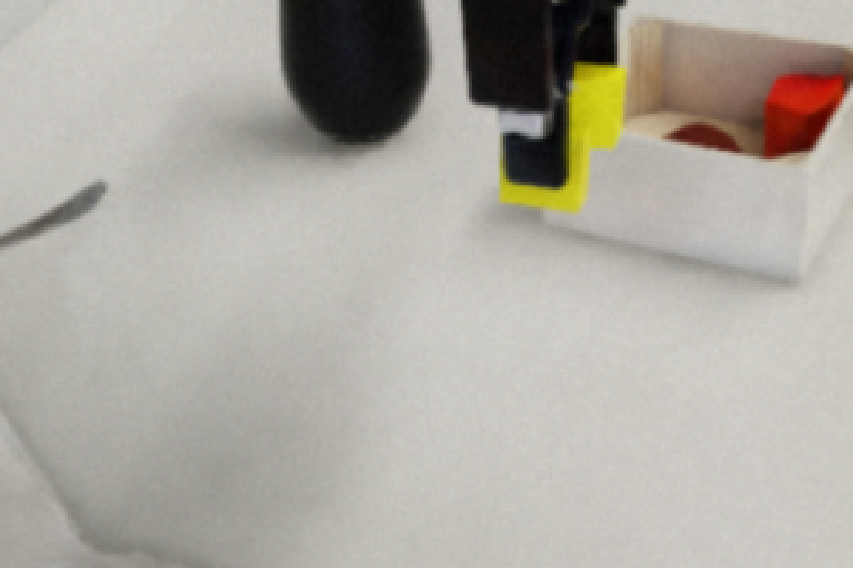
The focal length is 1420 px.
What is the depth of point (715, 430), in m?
0.590
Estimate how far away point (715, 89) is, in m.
0.790
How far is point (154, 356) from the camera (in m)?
0.682
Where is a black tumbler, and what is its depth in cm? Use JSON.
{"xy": [376, 89], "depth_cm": 79.7}
